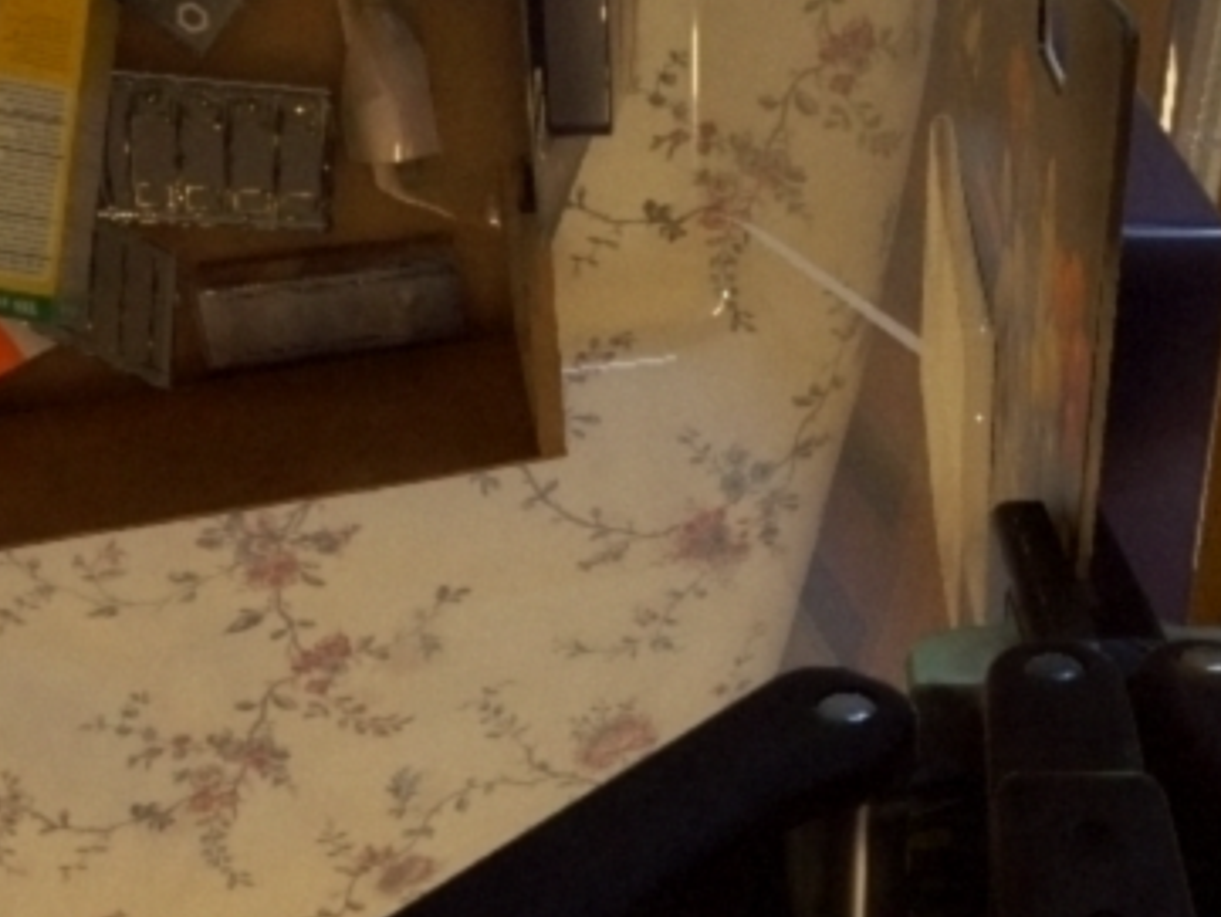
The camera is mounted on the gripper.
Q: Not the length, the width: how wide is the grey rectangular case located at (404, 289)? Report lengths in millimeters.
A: The grey rectangular case located at (404, 289): about 35 millimeters.
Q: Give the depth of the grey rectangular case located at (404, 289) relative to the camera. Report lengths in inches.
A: Estimated at 21.8 inches.
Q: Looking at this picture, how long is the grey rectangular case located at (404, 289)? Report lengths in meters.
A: My estimate is 0.093 meters.
